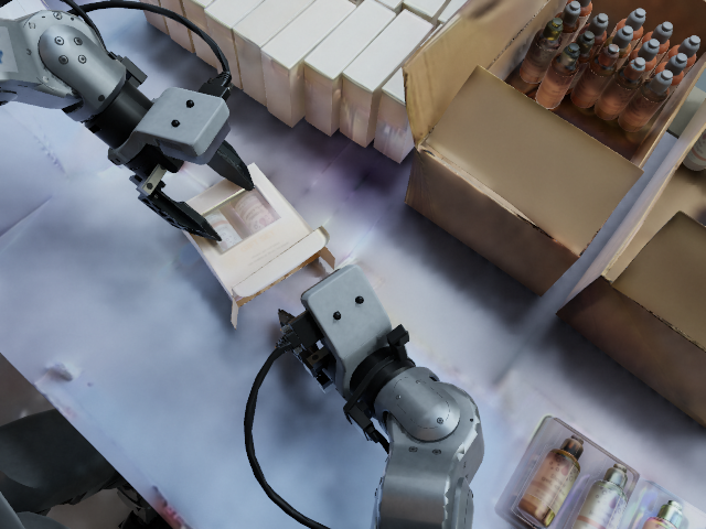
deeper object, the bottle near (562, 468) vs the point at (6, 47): bottle near (562, 468)
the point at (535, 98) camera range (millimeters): 653
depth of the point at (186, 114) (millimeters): 424
